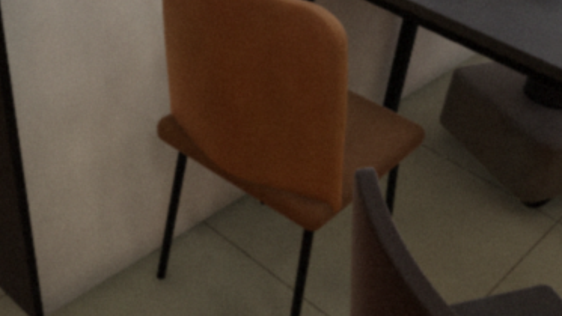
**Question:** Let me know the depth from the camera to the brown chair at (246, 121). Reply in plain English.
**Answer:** It's roughly 4.2 feet from the lens.

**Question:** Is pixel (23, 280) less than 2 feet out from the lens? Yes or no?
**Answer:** no

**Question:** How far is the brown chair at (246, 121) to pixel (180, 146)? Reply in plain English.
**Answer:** It's about 0.8 feet.

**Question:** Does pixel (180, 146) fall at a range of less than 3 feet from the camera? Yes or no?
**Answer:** no

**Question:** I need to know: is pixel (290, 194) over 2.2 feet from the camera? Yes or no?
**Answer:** yes

